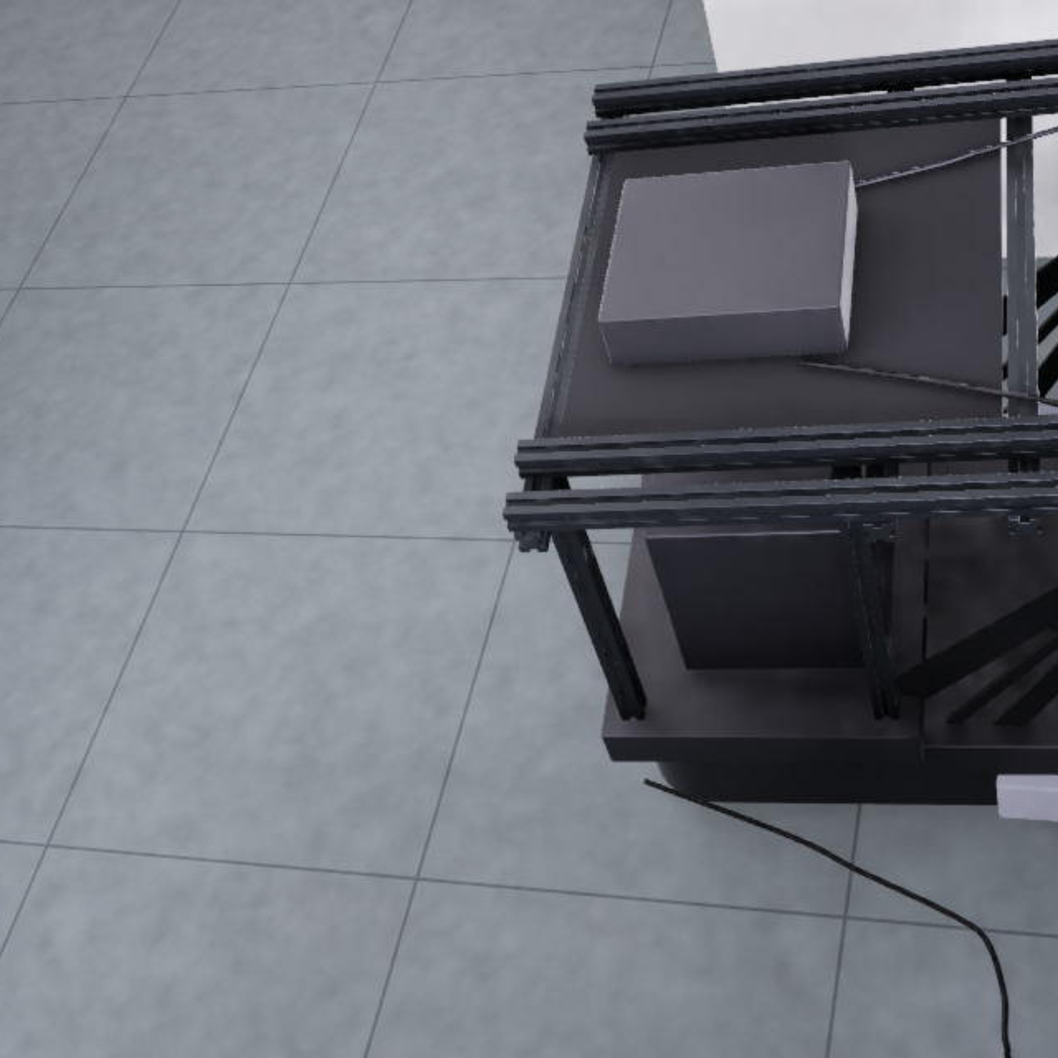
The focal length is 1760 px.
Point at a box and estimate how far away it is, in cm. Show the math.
Position in the image: (772, 223)
Edge pixels: (607, 270), (854, 256)
Size in pixels = √((854 − 607)² + (270 − 256)²) = 247 px
Real size ≈ 26.9 cm
Distance from the camera = focal length × real size / size in pixels = 1760 × 26.9 / 247 = 191.7 cm
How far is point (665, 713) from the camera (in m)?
2.24
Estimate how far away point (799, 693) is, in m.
2.22
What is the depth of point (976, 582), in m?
2.33
